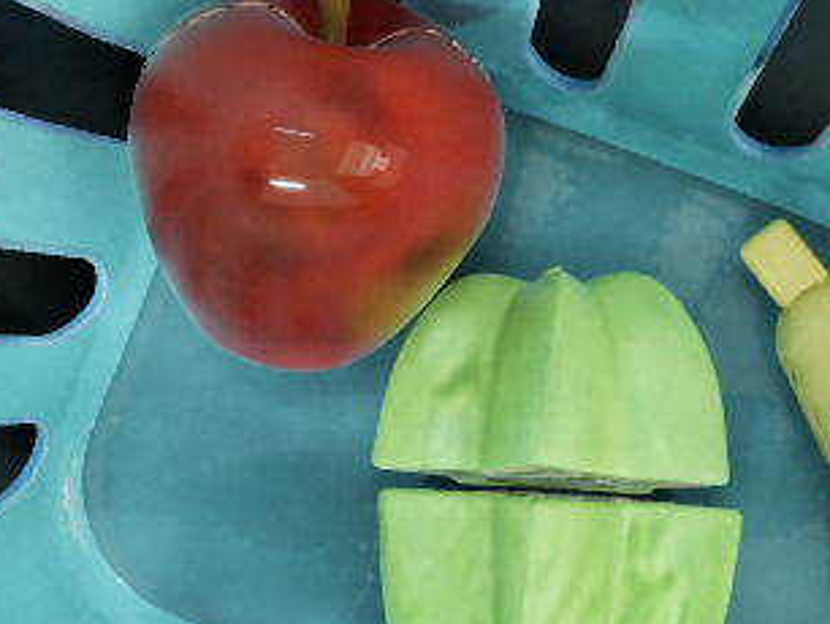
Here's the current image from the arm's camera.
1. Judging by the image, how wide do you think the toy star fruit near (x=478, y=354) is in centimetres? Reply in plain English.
3.2 centimetres or so.
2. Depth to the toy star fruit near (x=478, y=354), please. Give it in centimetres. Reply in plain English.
18.6 centimetres or so.
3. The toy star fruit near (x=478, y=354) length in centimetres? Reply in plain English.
I make the toy star fruit near (x=478, y=354) about 4.6 centimetres.
